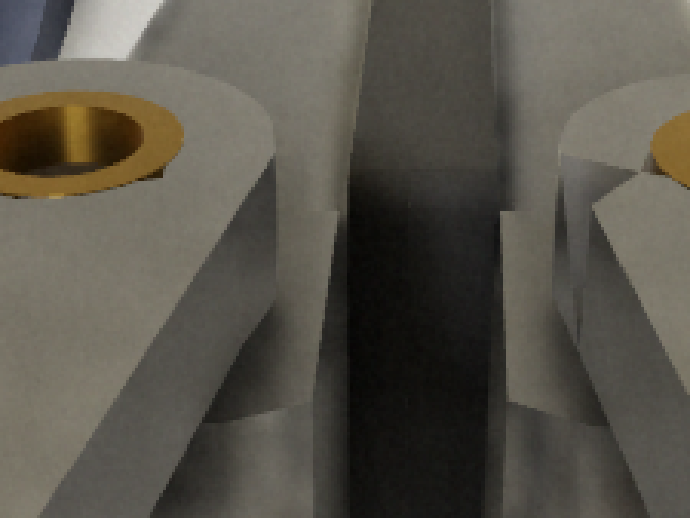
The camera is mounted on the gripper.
<question>Guess how far the spot at 437,495 is from the lens. (in cm) Write numbers in words.</question>
<answer>six centimetres</answer>
<question>distance the spot at 203,498 and the spot at 510,283
(in cm) Write numbers in words.</question>
<answer>one centimetre</answer>
<question>Please report the distance between the lens and the spot at 363,225. (in cm) Write numbers in words.</question>
<answer>five centimetres</answer>
